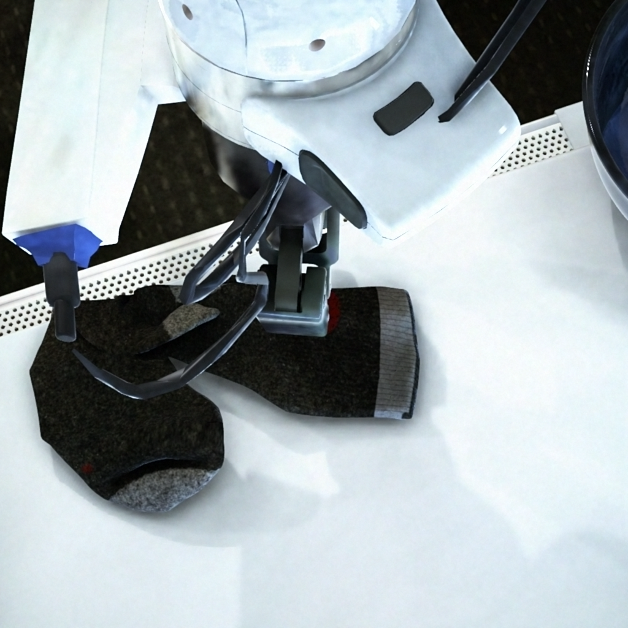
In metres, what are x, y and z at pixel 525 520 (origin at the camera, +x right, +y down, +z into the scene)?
(0.098, 0.096, 0.631)

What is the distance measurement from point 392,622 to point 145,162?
1.05 metres

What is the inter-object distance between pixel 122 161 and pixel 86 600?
0.23 metres

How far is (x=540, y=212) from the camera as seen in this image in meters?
0.69

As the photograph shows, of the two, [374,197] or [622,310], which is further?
[622,310]

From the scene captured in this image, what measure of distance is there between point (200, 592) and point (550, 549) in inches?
6.40

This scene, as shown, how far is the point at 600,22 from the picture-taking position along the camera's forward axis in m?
0.66

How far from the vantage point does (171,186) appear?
5.145 feet

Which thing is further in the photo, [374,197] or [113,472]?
[113,472]

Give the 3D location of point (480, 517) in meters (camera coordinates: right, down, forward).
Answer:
(0.078, 0.095, 0.631)

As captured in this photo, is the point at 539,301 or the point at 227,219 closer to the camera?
the point at 539,301

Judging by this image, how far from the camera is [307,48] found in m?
0.42

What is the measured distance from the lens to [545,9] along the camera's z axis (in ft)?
5.44

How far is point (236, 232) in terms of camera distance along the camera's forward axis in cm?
45.9

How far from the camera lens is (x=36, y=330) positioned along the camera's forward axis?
67.1 cm

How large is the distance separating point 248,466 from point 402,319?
10.2 centimetres

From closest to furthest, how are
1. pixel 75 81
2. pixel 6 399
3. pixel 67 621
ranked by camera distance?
1. pixel 75 81
2. pixel 67 621
3. pixel 6 399

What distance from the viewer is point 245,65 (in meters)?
0.43

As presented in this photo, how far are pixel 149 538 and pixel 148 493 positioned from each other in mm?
23

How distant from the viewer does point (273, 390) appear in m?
0.64

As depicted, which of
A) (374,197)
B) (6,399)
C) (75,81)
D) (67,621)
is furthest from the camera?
(6,399)

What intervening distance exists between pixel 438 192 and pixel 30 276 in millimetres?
1138

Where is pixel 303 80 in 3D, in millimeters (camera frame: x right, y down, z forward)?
(-3, -75, 433)
